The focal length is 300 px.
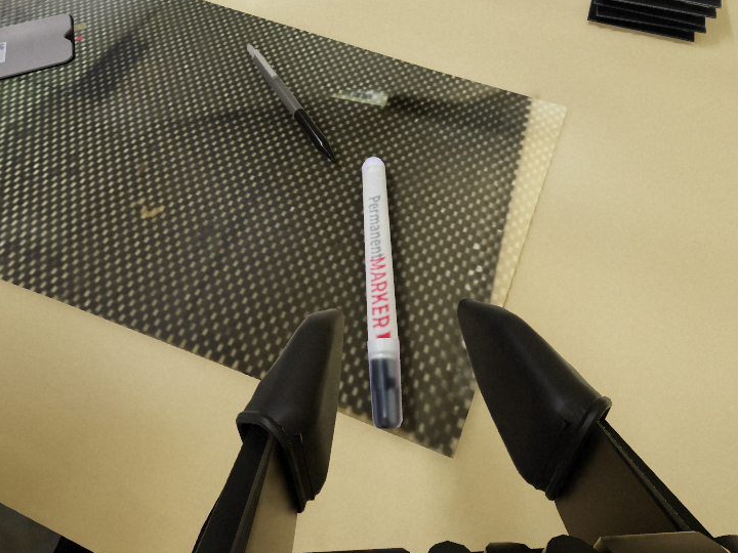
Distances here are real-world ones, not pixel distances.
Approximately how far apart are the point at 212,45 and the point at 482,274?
0.967 feet

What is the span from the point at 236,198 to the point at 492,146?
0.181 m

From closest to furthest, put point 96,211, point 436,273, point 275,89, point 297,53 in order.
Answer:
1. point 436,273
2. point 96,211
3. point 275,89
4. point 297,53

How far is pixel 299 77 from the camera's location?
0.779 ft

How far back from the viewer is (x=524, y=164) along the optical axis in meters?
0.200

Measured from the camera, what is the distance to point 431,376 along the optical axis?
154mm

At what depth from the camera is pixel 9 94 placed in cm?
23.9

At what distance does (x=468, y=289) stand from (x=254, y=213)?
0.467 ft

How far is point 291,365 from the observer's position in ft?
0.207

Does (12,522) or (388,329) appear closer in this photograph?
(388,329)

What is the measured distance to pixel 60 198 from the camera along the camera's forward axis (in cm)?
20.2

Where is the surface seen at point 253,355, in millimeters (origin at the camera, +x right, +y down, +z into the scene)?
(-62, 42, 161)

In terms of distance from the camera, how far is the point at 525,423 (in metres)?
0.062

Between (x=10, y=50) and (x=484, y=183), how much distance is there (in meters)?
0.408

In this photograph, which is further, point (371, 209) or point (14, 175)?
point (14, 175)

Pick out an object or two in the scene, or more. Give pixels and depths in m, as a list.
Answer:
- white marker (376, 302): 0.153 m

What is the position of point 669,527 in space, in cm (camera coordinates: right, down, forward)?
(3.9, 3.2, 3.8)

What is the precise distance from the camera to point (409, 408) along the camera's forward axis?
149mm
